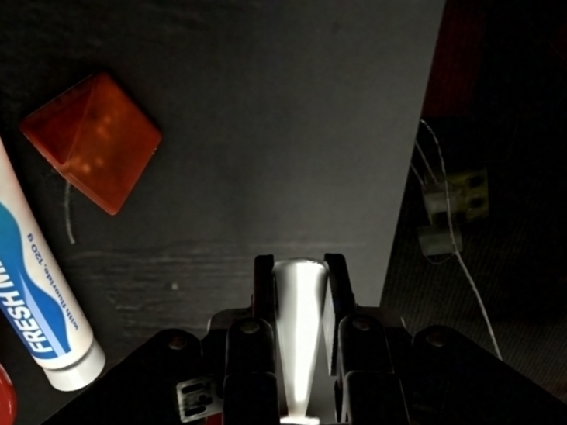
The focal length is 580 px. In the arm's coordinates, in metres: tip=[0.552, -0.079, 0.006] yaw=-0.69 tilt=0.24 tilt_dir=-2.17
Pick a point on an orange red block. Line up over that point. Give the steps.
Orange red block: pixel (76, 128)
Where the gripper would land: (287, 139)
Error right in the image ≈ -0.085 m
Error up in the image ≈ 0.018 m
Image right, in the arm's axes = (cos(yaw), sin(yaw)) = (cos(-0.69), sin(-0.69)) = (0.771, -0.637)
Image up, in the arm's axes = (-sin(yaw), cos(yaw)) = (0.637, 0.771)
Move = error right * image right + error up * image up = -0.085 * (0.771, -0.637) + 0.018 * (0.637, 0.771) = (-0.054, 0.068) m
Goal = tip + move = (0.552, -0.079) + (-0.054, 0.068) = (0.498, -0.011) m
Distance to move = sqrt((-0.054)^2 + 0.068^2) = 0.087 m
Lined up to begin with (within 0.02 m)? 0.087 >= 0.02, so no
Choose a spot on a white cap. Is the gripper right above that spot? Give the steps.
White cap: pixel (76, 381)
Where the gripper would land: (287, 139)
Error right in the image ≈ -0.114 m
Error up in the image ≈ -0.133 m
Image right, in the arm's axes = (cos(yaw), sin(yaw)) = (cos(-0.69), sin(-0.69)) = (0.771, -0.637)
Image up, in the arm's axes = (-sin(yaw), cos(yaw)) = (0.637, 0.771)
Move = error right * image right + error up * image up = -0.114 * (0.771, -0.637) + (-0.133) * (0.637, 0.771) = (-0.173, -0.030) m
Goal = tip + move = (0.552, -0.079) + (-0.173, -0.030) = (0.379, -0.109) m
Distance to move = sqrt((-0.173)^2 + (-0.030)^2) = 0.176 m
Lined up (within 0.02 m)? 0.176 >= 0.02, so no
